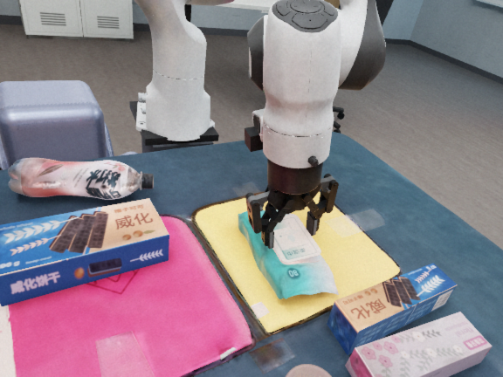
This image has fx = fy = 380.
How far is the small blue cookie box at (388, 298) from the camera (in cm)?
54.0
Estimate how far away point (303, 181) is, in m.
0.486
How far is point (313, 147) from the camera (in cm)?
44.8
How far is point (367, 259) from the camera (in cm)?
65.8
